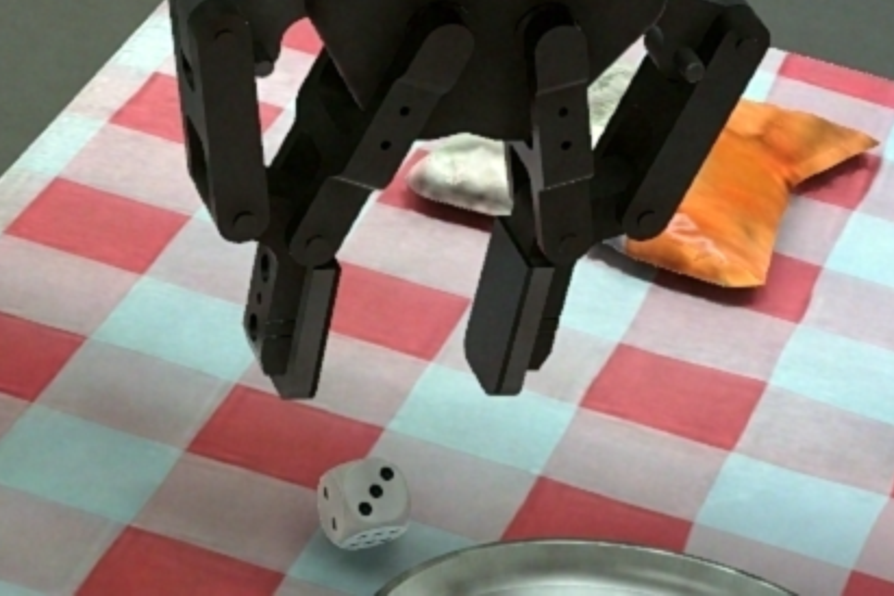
**For my lab report, what is the width of the white die at x=373, y=510? Reply in plain English.**
I'd put it at 2.3cm.

